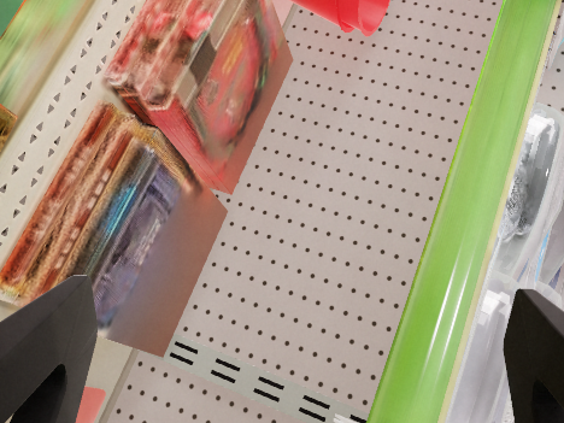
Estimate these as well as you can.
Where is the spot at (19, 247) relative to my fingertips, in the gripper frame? left 21.6 centimetres, down 22.1 centimetres, forward 28.7 centimetres
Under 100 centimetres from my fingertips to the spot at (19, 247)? yes
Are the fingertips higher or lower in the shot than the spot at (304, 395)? higher
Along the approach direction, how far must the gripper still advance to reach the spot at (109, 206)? about 33.0 centimetres
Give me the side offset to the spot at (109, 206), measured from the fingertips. left 16.2 centimetres
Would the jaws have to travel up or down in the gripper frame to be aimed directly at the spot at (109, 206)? down
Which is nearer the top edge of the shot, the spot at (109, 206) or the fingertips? the spot at (109, 206)
